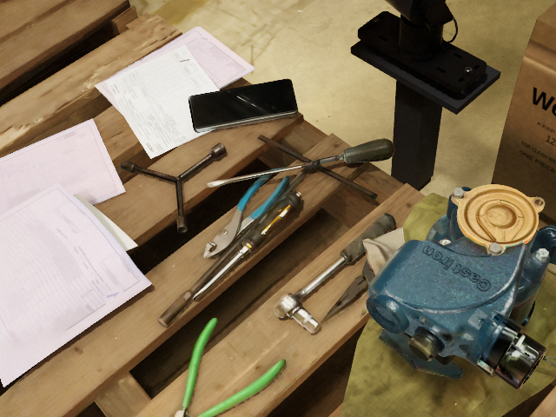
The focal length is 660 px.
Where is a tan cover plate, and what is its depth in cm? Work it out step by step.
Location: (502, 212)
Edges: (460, 228), (544, 204)
Span in pixels = √((544 - 460)² + (228 - 204)²) = 87 px
True span ≈ 8.4 cm
Distance from the camera = focal length × true span / span in pixels = 660 × 8.4 / 87 = 63.7 cm
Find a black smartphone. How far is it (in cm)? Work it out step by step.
Location: (276, 94)
Edges: (191, 114), (295, 96)
Span in pixels = √((295 - 191)² + (114 - 96)²) = 106 px
True span ≈ 16.2 cm
Distance from the camera = focal length × true span / span in pixels = 660 × 16.2 / 106 = 100.9 cm
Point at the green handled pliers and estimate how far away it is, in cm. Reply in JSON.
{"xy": [281, 364], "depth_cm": 74.8}
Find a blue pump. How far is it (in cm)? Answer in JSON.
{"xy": [443, 310], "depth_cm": 56.4}
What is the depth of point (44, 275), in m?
0.812
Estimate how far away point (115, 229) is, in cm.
85.9
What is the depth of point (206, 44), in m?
1.116
